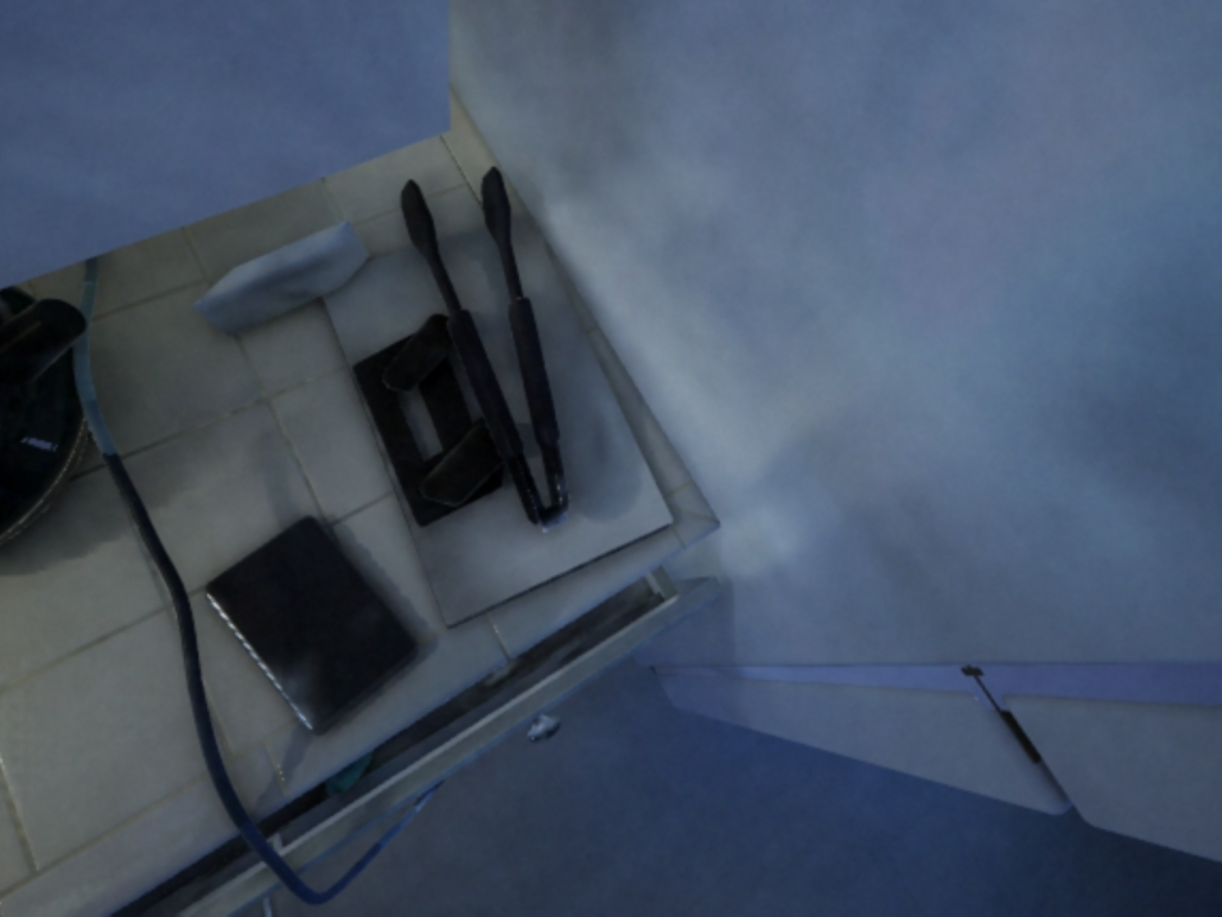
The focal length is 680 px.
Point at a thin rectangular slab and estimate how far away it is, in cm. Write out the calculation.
Position in the image: (268, 595)
Edges: (254, 550), (371, 696)
Span in pixels = √((371 - 254)² + (696 - 550)²) = 187 px
True span ≈ 12.9 cm
Depth = focal length × true span / span in pixels = 680 × 12.9 / 187 = 46.9 cm
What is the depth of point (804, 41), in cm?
24.5
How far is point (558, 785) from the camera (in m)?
1.273
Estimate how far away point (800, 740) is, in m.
0.674
